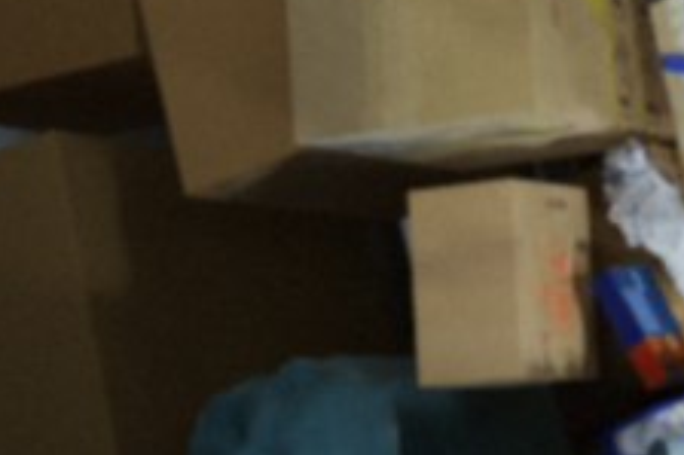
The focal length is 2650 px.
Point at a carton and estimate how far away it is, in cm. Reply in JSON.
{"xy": [520, 300], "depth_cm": 369.2}
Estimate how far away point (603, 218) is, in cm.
388.6
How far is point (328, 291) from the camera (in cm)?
489.3
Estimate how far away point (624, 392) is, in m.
3.845
